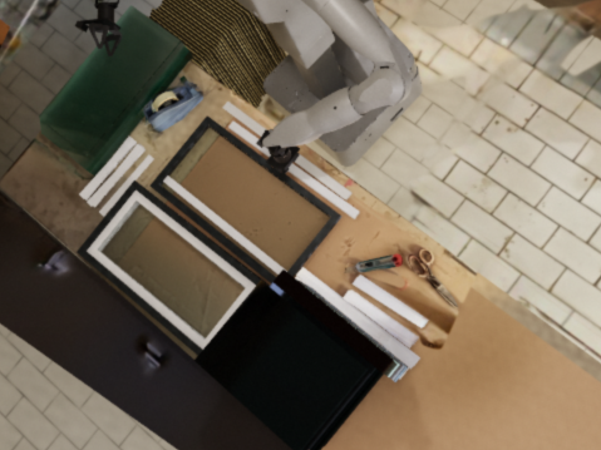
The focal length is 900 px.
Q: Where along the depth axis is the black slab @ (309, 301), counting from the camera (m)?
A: 2.58 m
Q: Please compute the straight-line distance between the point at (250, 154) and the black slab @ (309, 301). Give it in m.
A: 0.72 m
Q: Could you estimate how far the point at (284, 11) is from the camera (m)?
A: 2.97 m
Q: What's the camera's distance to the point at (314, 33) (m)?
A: 3.21 m
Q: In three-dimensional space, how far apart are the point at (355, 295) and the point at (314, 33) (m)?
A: 0.97 m
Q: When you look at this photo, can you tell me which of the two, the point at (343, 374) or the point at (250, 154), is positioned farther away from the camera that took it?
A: the point at (250, 154)
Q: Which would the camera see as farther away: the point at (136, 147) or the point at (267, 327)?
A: the point at (136, 147)
